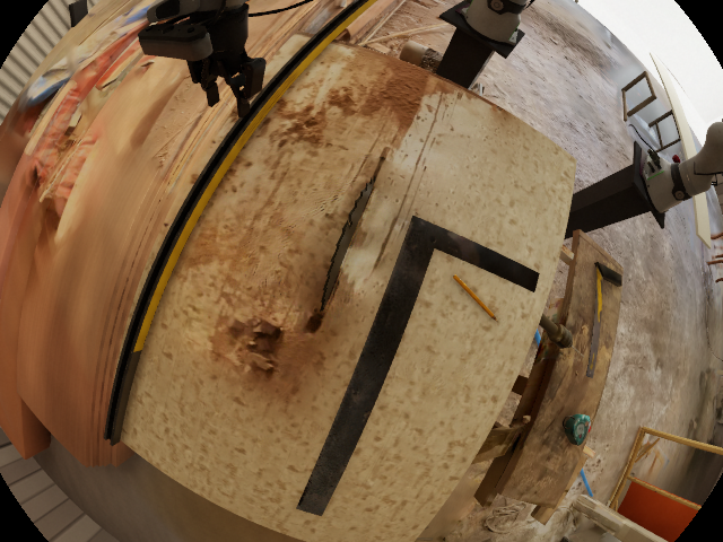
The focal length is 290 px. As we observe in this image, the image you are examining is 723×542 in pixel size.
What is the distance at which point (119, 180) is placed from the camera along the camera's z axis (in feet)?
2.550

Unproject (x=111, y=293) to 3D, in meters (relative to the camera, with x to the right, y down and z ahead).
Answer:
(-0.902, 0.079, 0.749)

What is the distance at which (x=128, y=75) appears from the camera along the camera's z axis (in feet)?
2.729

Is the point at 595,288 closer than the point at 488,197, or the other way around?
the point at 488,197

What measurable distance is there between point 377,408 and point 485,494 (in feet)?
1.478

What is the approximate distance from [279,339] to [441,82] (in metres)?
0.586

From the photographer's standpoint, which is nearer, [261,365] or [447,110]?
[261,365]

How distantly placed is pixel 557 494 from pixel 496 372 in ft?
1.701

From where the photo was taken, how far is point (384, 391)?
436 mm

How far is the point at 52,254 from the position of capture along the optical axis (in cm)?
70.4

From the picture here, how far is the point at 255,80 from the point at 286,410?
1.636 feet

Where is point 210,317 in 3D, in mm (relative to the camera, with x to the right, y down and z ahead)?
(-253, 79, 429)

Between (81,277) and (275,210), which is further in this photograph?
(81,277)

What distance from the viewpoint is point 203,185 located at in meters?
0.417

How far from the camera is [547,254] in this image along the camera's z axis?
0.472 meters

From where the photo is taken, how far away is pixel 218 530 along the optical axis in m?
0.900

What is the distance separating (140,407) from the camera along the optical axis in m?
0.403
